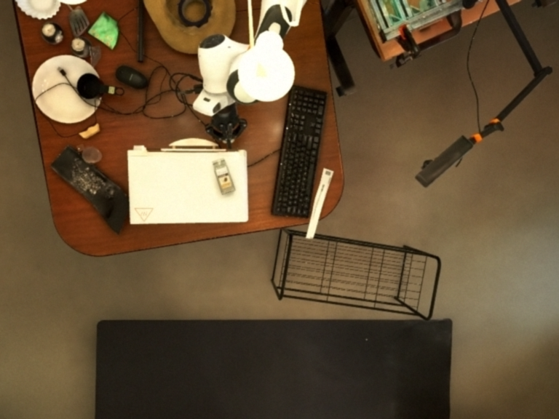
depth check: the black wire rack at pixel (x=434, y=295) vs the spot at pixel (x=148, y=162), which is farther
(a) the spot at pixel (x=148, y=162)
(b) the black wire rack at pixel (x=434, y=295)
b

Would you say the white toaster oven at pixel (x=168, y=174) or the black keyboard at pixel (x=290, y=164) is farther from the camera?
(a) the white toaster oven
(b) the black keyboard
b

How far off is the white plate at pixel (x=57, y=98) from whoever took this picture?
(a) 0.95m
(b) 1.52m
b

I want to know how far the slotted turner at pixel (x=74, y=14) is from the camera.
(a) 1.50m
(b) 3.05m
a

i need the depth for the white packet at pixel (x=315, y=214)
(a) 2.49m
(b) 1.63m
b

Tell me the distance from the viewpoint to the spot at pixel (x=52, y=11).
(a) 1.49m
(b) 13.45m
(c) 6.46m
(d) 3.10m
a

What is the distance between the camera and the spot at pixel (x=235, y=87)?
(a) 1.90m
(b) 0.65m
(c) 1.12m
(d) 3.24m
c

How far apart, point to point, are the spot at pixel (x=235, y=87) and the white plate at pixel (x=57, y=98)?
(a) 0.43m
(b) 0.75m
b

